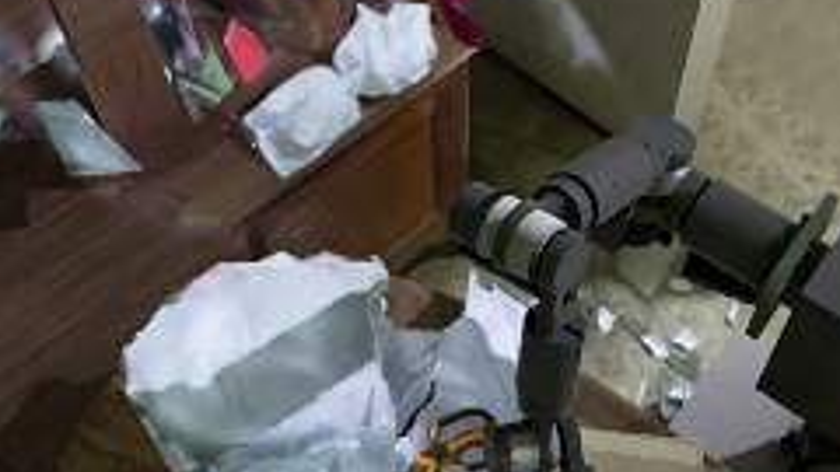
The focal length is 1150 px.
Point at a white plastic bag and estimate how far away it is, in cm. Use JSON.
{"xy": [215, 389], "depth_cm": 133.4}
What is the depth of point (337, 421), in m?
1.406
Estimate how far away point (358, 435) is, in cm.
142.1
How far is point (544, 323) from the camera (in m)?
1.164
